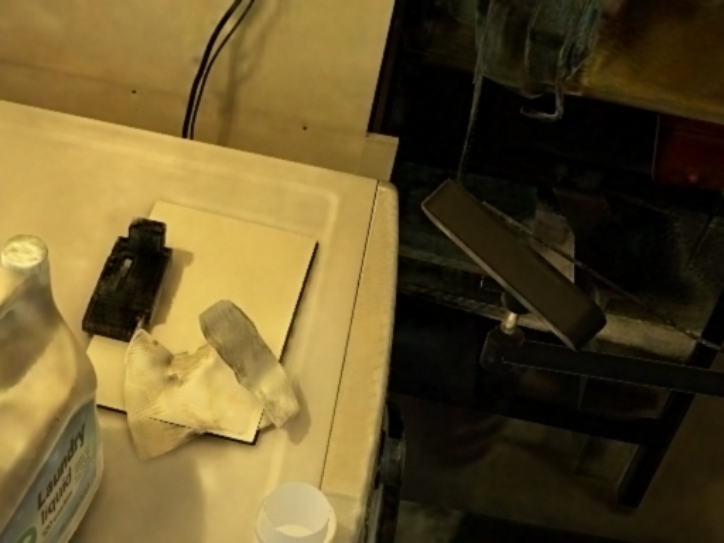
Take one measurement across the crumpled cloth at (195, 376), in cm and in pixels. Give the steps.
True size ~ 15.0 cm
Edge pixels: (124, 392), (276, 358)
Size in pixels = sqrt((276 - 124)**2 + (392 - 358)**2) = 156 px
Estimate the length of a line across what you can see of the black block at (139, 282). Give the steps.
True size ~ 6.4 cm
Edge pixels: (103, 269), (162, 291)
Size in pixels = sqrt((162 - 103)**2 + (291 - 269)**2) = 63 px
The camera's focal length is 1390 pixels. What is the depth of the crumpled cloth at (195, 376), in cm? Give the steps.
Depth = focal length * true size / size in pixels = 1390 * 15.0 / 156 = 133.7 cm
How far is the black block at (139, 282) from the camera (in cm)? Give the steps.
Depth = focal length * true size / size in pixels = 1390 * 6.4 / 63 = 141.2 cm
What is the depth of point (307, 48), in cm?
165.6
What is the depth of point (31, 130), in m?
1.59
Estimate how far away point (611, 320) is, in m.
2.28
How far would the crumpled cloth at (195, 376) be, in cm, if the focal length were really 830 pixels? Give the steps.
Depth = focal length * true size / size in pixels = 830 * 15.0 / 156 = 79.8 cm
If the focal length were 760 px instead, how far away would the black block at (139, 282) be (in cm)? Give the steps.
Depth = focal length * true size / size in pixels = 760 * 6.4 / 63 = 77.2 cm
